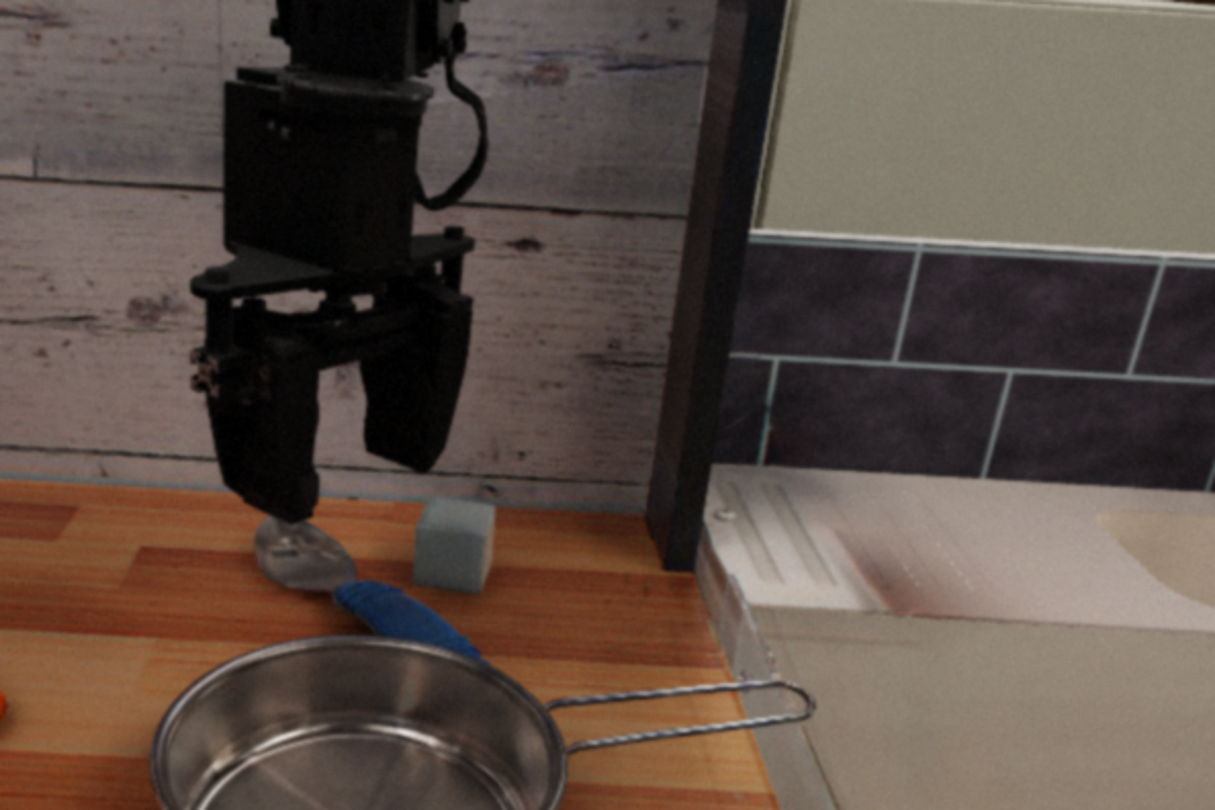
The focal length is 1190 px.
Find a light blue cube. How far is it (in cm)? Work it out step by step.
Location: (455, 565)
Edge pixels: (447, 590), (459, 501)
Apparent size = √((459 - 447)² + (590 - 501)²) = 90 px
Real size ≈ 3.2 cm
Distance = focal length · real size / apparent size = 1190 · 3.2 / 90 = 42.3 cm
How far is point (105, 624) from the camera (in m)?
0.384
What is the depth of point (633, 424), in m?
0.463
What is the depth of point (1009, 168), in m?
0.970
